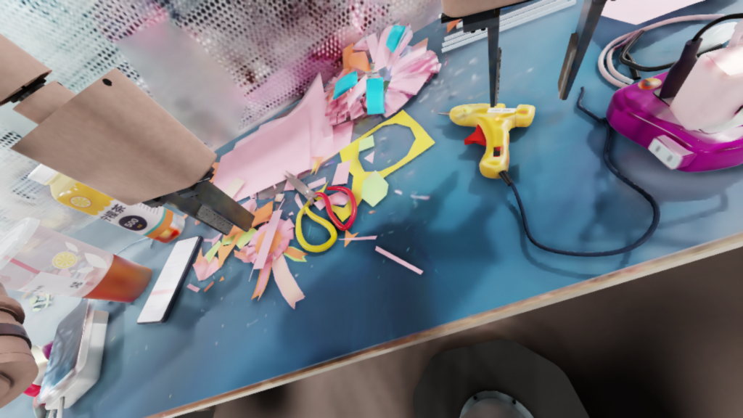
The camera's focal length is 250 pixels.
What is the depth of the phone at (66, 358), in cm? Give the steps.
Physical span ~ 16.0 cm
Endpoints: (58, 391), (83, 299)
Apparent span = sqrt((83 - 58)**2 + (391 - 299)**2) = 95 px
Depth = focal length * physical span / apparent span = 250 * 16.0 / 95 = 42.1 cm
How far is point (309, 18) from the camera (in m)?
0.517
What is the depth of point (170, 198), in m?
0.294
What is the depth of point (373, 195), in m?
0.356
